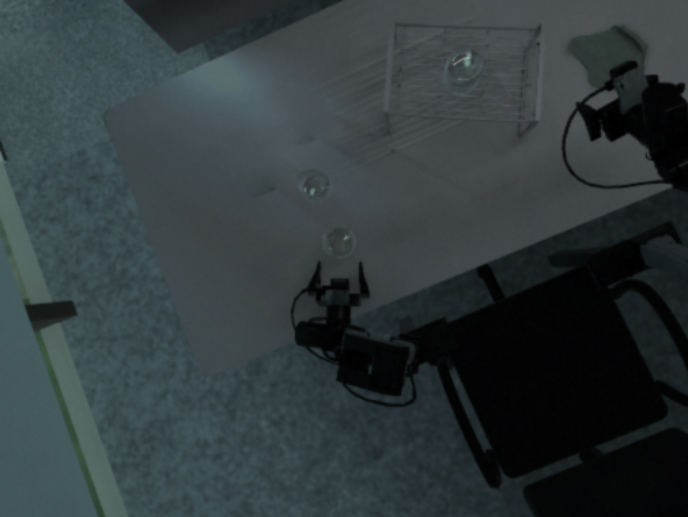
The camera sees point (626, 124) at a depth of 1.23 m.
The metal wire shelf at (388, 83) sits 1.51 m from the camera.
The image puts the clear glass jar at (461, 65) at a depth of 1.41 m.
Point (685, 146) has a depth from the camera of 1.13 m.
The depth of point (539, 74) exceeds that of point (389, 382) by 0.23 m.
